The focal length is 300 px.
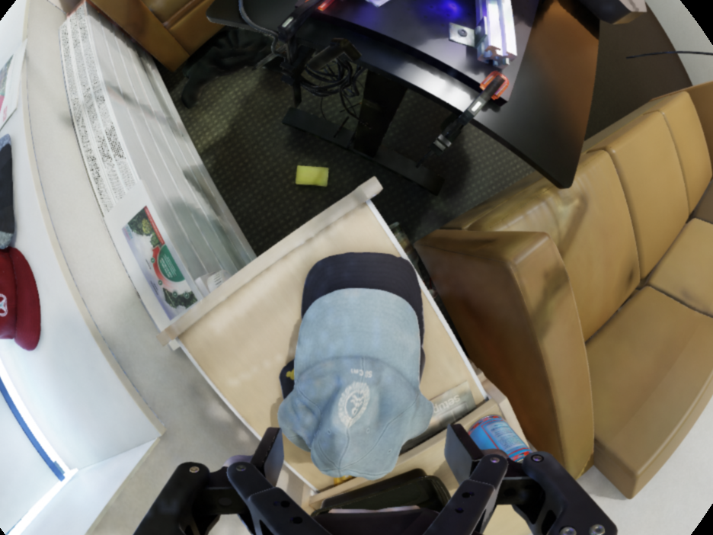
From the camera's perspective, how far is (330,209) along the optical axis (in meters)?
0.37

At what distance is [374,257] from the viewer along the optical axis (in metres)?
0.36

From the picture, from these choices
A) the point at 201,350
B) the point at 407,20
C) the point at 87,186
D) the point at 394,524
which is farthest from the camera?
the point at 87,186

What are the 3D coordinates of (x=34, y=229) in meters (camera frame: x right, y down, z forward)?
(-0.505, -0.064, 0.264)

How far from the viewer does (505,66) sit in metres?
0.29

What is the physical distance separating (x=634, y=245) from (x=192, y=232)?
128.5 cm

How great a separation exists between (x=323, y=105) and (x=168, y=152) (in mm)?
623

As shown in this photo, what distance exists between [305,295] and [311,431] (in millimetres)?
173

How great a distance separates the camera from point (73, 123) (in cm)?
40.0

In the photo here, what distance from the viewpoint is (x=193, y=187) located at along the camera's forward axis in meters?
0.68

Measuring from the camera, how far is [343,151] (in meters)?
1.04

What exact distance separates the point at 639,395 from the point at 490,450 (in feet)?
2.67

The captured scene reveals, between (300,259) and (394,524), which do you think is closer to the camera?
(394,524)

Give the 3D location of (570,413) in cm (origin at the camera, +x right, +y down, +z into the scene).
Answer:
(44.5, 29.7, 45.0)

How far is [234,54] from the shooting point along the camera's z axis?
3.053 ft

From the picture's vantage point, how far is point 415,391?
1.156 feet

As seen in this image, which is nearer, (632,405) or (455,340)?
(455,340)
